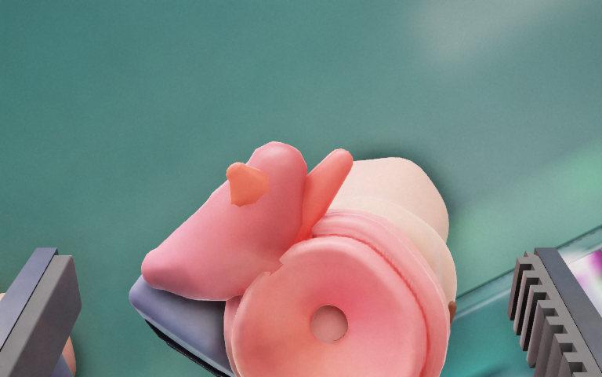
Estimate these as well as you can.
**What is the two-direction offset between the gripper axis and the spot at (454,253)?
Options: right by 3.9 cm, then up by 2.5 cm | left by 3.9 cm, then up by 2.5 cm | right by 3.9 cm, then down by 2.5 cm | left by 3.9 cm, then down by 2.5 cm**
right by 3.9 cm, then down by 2.5 cm

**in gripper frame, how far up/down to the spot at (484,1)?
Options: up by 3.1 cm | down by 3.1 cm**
up by 3.1 cm

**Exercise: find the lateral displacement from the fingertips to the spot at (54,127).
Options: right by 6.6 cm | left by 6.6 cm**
left by 6.6 cm

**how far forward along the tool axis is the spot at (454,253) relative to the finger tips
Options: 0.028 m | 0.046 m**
0.046 m

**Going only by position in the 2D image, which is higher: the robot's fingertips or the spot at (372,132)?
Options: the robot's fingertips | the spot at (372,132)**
the spot at (372,132)

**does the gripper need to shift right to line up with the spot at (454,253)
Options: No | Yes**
Yes

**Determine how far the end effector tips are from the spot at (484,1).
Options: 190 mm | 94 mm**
94 mm

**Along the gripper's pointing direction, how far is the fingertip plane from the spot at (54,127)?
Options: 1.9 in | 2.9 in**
2.9 in

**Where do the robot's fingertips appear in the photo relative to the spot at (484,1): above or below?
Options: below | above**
below

